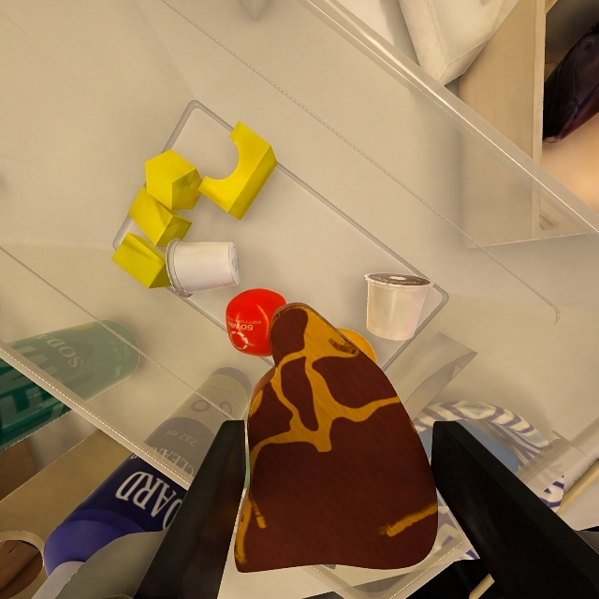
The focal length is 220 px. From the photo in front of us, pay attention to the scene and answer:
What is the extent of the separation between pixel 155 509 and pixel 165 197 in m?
0.195

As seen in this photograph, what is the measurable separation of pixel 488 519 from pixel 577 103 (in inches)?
9.38

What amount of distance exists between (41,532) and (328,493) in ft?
0.826

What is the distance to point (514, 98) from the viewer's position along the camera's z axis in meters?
0.127

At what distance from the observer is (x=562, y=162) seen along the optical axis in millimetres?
168

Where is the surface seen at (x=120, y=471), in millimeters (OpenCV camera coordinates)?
(-90, 86, 108)

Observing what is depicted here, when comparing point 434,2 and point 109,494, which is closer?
point 109,494

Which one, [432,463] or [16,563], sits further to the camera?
[16,563]

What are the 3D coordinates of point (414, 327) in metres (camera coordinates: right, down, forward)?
(0.087, 0.021, 0.163)

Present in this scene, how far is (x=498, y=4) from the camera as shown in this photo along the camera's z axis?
0.456 feet

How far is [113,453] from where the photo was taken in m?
0.225

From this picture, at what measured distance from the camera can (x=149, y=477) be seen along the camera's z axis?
105mm

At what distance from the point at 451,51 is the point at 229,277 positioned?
0.218m

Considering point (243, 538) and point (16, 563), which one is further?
point (16, 563)

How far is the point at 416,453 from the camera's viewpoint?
6.5 centimetres

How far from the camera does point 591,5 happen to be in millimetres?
122

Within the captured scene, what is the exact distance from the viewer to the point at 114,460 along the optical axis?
220 millimetres
